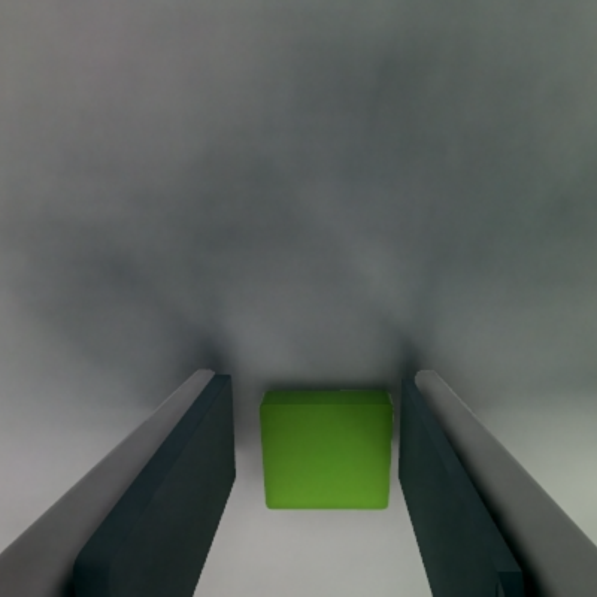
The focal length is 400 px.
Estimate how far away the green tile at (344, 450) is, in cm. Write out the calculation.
Actual size ~ 2.5 cm
Edge pixels: (263, 450), (391, 450)
Size in the image = 391 - 263 = 128 px
Depth = focal length * actual size / size in the image = 400 * 2.5 / 128 = 7.8 cm
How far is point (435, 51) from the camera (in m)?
0.062
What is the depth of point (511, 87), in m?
0.063
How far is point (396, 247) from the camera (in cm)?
7.1
